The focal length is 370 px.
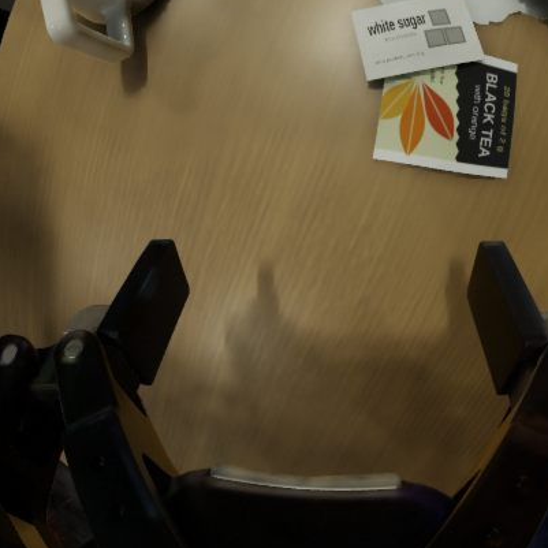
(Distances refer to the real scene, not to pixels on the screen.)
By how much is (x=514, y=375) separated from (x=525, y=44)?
15.2 cm

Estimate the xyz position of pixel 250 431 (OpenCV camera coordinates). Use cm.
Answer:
(-1.8, 10.3, 23.4)

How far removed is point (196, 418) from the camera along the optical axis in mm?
244

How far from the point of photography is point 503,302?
7.4 centimetres

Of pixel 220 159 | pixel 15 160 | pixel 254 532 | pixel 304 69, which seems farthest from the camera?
pixel 15 160

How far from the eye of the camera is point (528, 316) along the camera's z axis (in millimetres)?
68

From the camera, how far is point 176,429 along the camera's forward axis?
0.254 metres

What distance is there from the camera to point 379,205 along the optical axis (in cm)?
16.6

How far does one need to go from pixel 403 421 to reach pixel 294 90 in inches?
7.51

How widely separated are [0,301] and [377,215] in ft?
1.057

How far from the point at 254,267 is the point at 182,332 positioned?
0.218ft

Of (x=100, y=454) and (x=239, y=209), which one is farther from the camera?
(x=239, y=209)

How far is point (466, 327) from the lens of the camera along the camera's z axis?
6.83 inches

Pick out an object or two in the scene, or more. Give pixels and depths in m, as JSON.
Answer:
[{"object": "tea packet", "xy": [466, 127], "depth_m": 0.139}, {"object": "white paper packet", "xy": [448, 25], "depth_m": 0.124}]

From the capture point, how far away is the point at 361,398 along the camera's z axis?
8.00 inches

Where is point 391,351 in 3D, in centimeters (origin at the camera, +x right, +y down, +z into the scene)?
(5.9, 4.3, 18.9)

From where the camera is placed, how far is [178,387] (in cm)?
23.8

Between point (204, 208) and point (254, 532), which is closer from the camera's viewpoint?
point (254, 532)
